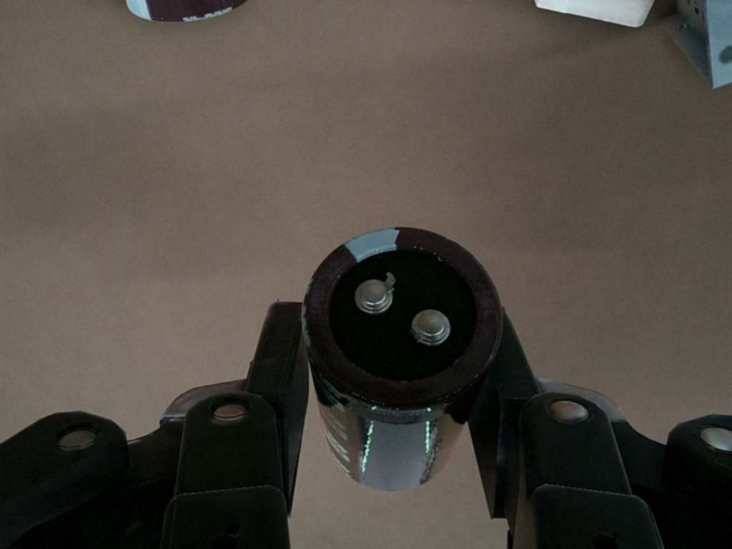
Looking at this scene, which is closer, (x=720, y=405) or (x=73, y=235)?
(x=73, y=235)

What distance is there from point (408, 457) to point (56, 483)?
6.2cm

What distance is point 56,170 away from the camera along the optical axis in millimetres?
219

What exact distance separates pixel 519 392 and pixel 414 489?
0.832 feet

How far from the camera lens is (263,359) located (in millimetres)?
111

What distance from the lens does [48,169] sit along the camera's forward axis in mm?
219

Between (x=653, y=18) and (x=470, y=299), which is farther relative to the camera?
(x=653, y=18)

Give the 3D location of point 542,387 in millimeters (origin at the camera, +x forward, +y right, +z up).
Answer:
(109, 28, -18)

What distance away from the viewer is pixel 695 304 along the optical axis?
0.26 meters

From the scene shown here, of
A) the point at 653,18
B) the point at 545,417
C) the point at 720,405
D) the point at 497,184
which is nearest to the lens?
the point at 545,417

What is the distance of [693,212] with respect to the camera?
0.23 metres

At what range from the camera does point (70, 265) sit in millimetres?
246

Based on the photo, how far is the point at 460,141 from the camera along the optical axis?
0.21 metres

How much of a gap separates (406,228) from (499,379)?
2.8cm

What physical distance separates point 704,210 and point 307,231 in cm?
13.0

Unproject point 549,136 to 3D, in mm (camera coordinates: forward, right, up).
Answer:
(210, 55, 41)

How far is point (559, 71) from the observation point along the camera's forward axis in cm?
19.6

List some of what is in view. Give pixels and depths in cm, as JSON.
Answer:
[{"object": "electrolytic capacitor", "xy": [367, 329], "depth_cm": 10.5}]
